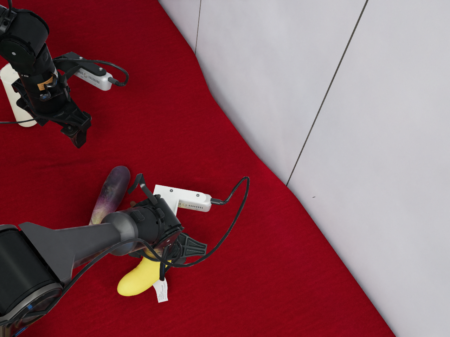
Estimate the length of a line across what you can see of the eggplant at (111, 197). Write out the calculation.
True size ~ 4.6 cm
Edge pixels: (100, 193), (121, 201)
Apparent size = sqrt((121 - 100)**2 + (201 - 193)**2) = 22 px
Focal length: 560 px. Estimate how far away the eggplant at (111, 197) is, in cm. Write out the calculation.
Distance = focal length * true size / apparent size = 560 * 4.6 / 22 = 117.1 cm
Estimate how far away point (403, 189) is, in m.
0.859
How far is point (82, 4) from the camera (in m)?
1.387
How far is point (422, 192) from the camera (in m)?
0.820
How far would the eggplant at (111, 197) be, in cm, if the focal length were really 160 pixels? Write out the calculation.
Distance = focal length * true size / apparent size = 160 * 4.6 / 22 = 33.5 cm
